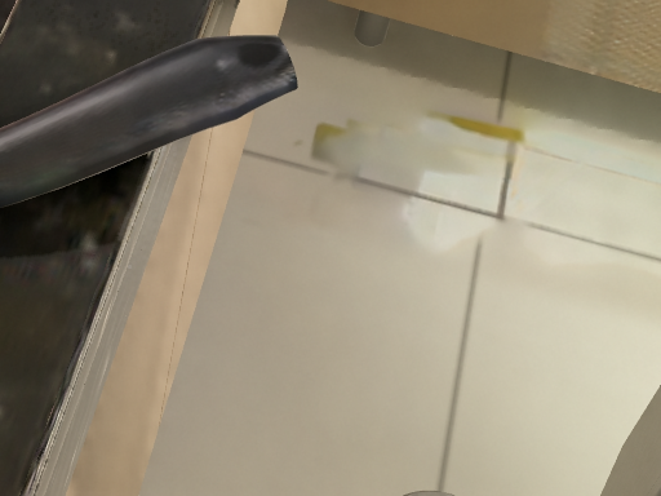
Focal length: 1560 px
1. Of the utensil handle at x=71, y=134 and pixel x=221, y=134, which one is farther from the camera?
Pixel x=221, y=134.
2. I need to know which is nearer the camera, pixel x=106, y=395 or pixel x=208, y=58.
Pixel x=208, y=58.
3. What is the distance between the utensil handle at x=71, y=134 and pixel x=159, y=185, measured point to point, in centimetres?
7.8 centimeters.
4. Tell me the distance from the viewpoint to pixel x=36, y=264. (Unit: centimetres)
42.7 centimeters.
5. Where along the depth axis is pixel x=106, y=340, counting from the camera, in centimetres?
47.1 centimeters.
